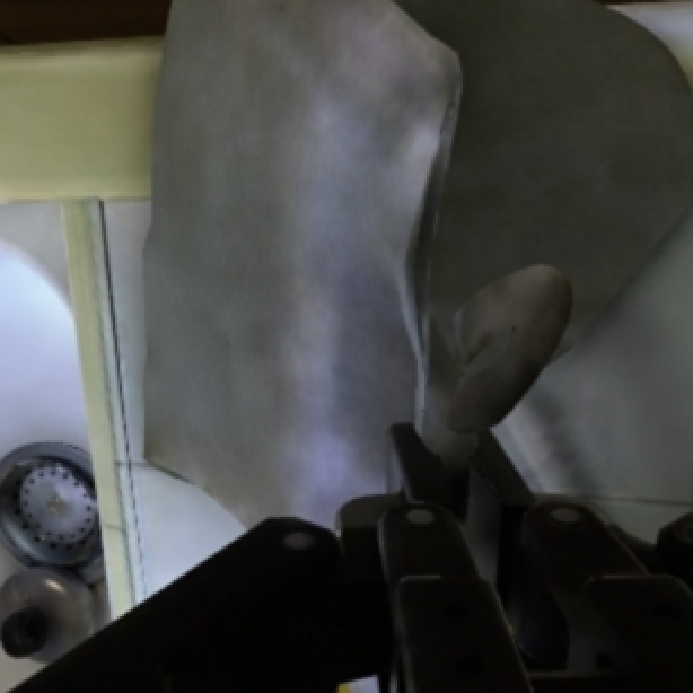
1. From where this photo was taken, how far away is the grey cloth at (439, 138)? Measure in centimeters. Round it. Number only.
14
2. Farther one, the sink drain strainer at (59, 531) or the spot at (477, 518)?
sink drain strainer at (59, 531)
3. Which one is closer up, the spot at (475, 660) or the metal cap at (59, 606)?
spot at (475, 660)
4. What depth would a depth sensor at the camera report for the spot at (3, 165)? Measure in centimeters. Round it. Number only.
31
5. Does the spot at (174, 637) appear closer to the camera than the spot at (102, 168) in this picture?
Yes.
6. What's the depth of the spot at (448, 549) in this frame? Measure in centimeters. Round it. Number only.
11
